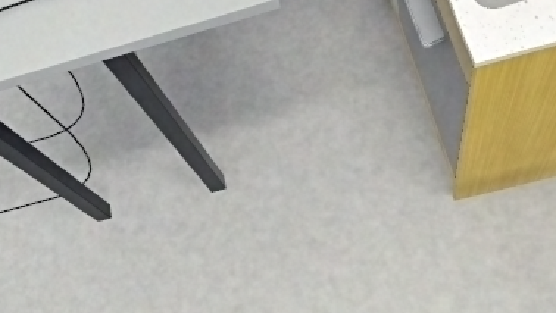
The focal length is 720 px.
Q: what's the real distance pixel (359, 246) to pixel (253, 218)
Give it in cm.
A: 23 cm
Q: Looking at this photo, what's the depth of pixel (253, 218) in cm?
A: 155 cm
Q: How long would a straight line from pixel (297, 281) to pixel (283, 66) be in cm?
A: 49 cm
Q: How far does the camera sit from pixel (297, 281) in cm?
A: 149 cm
Q: Find the depth of pixel (283, 66). Give it in cm.
A: 166 cm
Q: Compute the depth of pixel (359, 246) in camera coordinates. Give it in cm.
A: 149 cm
Q: Distance between pixel (197, 290) and pixel (478, 210) please
Give it in cm.
A: 59 cm
